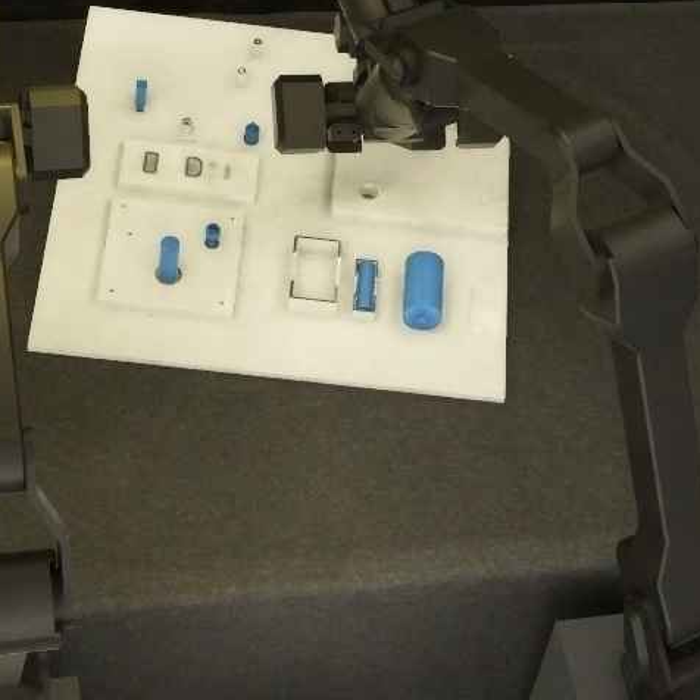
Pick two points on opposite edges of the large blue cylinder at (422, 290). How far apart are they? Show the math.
Physical size ≈ 6.6 cm
Edges: (421, 330), (424, 251)
Size in the image = sqrt((424 - 421)^2 + (330 - 251)^2) = 79 px
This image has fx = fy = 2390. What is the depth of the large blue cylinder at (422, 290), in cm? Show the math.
Distance from the camera = focal length * physical size / size in the image = 2390 * 6.6 / 79 = 199.7 cm
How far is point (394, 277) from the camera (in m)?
1.994
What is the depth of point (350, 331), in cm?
195.1
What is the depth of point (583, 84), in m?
2.179
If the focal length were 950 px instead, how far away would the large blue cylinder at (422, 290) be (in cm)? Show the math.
Distance from the camera = focal length * physical size / size in the image = 950 * 6.6 / 79 = 79.4 cm
